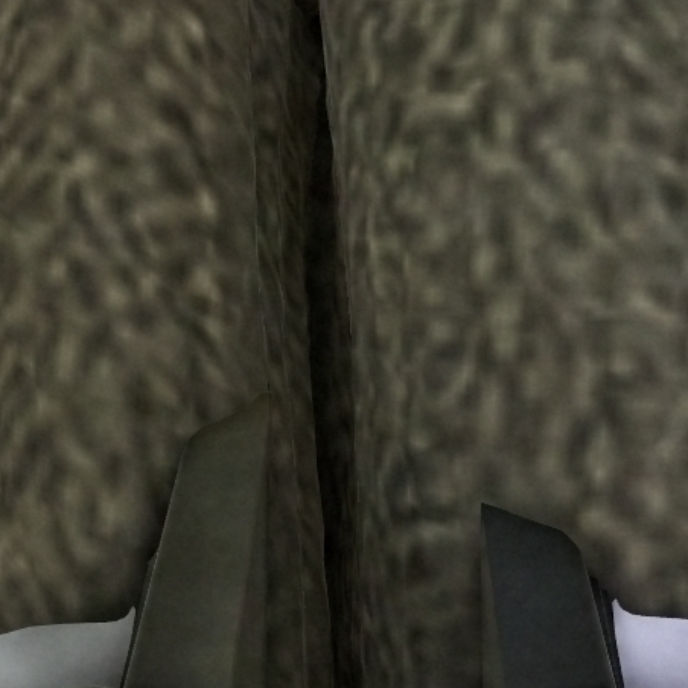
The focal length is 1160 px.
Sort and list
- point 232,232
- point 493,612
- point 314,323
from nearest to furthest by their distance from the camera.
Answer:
1. point 493,612
2. point 232,232
3. point 314,323

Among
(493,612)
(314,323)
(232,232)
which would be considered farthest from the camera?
(314,323)

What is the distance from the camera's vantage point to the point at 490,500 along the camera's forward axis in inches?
3.17

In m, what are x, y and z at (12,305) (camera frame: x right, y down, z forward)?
(-0.026, -0.003, 0.092)

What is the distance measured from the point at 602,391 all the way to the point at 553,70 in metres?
0.02

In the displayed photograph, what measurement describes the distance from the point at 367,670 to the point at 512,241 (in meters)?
0.04

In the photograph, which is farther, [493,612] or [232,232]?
[232,232]

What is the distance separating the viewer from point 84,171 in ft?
0.30

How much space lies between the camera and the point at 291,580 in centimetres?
9.5

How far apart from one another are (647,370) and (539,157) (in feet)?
0.06

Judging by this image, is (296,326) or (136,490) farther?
(296,326)

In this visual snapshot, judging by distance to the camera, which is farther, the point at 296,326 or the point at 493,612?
the point at 296,326

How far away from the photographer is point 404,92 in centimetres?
8.9

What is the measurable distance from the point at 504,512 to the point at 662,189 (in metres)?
0.03

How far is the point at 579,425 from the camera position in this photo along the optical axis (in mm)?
78

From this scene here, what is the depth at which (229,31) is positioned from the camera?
9.8 centimetres

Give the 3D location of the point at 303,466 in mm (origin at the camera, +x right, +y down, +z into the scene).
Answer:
(-4, 11, 105)

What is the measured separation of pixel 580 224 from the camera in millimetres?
80

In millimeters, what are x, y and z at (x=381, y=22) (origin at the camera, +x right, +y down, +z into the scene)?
(3, -25, 92)

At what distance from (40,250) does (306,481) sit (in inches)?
1.25

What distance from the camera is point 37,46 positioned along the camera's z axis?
9.4 cm

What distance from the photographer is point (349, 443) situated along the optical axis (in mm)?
111

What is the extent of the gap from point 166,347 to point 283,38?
0.117ft
